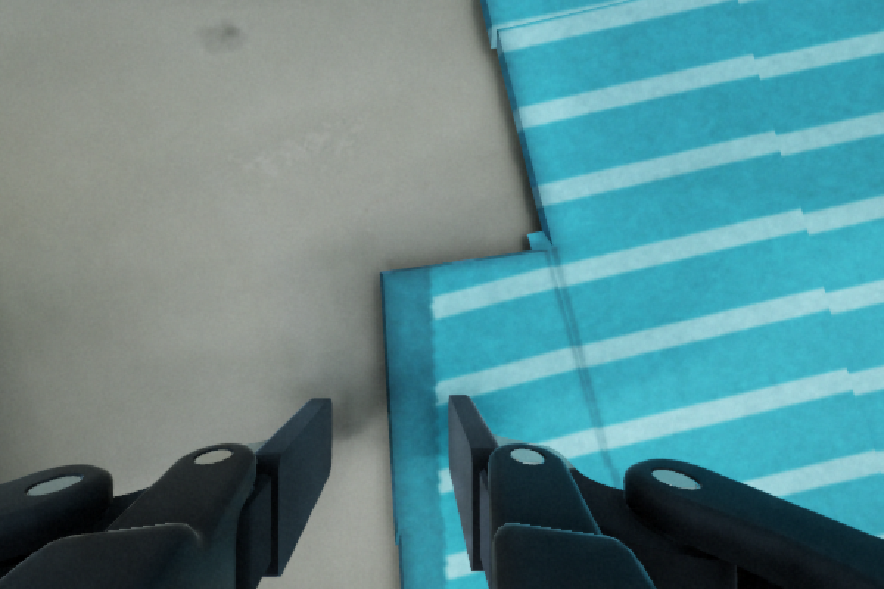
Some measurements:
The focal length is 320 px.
To line the hand up with pixel (279, 90), how far left or right, and how far up or down?
[1] right 1.5 in; up 4.3 in [2] left 1.5 in; up 4.3 in [3] left 1.5 in; down 4.3 in [4] right 1.5 in; down 4.3 in
[2] left 1.5 in; up 4.3 in
To aim at pixel (53, 224), where should the TCP go, across and up or down?
[1] right 4.4 in; down 2.5 in [2] left 4.4 in; up 2.5 in [3] left 4.4 in; down 2.5 in [4] right 4.4 in; up 2.5 in
[2] left 4.4 in; up 2.5 in
How far is pixel (53, 224) in front of your fingers, counting only the gripper's forward direction?
[1] 0.9 in [2] 0.4 in [3] 2.0 in
[2] 0.4 in
